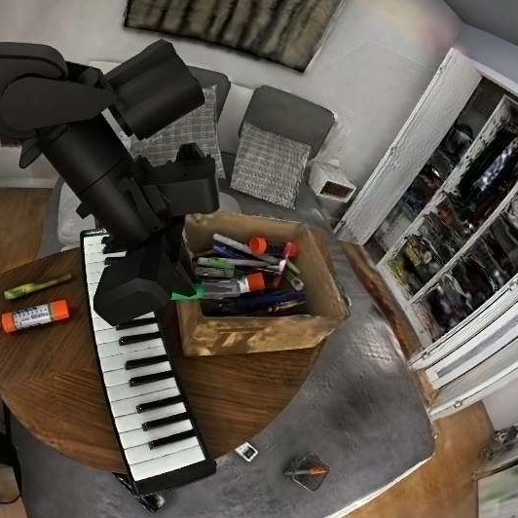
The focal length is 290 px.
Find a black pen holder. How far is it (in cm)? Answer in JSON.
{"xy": [298, 477], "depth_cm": 77.0}
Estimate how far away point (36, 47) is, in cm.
11.4
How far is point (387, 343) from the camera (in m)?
1.292
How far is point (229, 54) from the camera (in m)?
1.439
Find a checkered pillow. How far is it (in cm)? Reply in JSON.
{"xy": [273, 172], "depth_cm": 159.1}
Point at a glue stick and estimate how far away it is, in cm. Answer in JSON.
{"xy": [260, 244], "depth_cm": 47.9}
